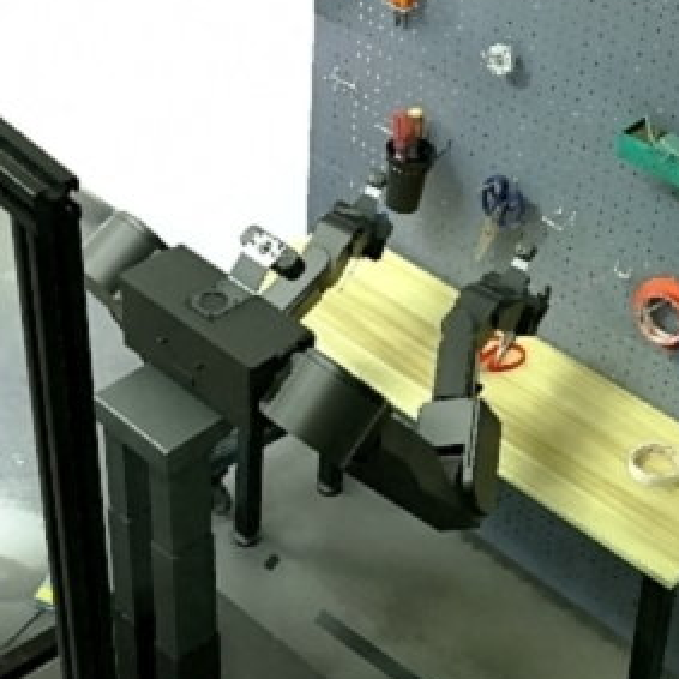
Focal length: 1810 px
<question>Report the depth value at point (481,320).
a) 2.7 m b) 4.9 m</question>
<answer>a) 2.7 m</answer>
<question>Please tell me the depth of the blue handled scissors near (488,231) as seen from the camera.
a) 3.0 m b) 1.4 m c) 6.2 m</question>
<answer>a) 3.0 m</answer>
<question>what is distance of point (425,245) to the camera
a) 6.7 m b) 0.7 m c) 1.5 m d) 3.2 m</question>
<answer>d) 3.2 m</answer>
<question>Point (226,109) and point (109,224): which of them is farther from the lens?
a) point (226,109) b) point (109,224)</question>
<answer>a) point (226,109)</answer>
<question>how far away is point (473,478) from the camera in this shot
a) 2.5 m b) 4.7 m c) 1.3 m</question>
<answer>a) 2.5 m</answer>
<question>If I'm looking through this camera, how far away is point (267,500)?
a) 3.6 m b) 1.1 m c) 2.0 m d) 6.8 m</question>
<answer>a) 3.6 m</answer>
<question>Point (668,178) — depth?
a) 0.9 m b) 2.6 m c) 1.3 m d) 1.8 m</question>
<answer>b) 2.6 m</answer>
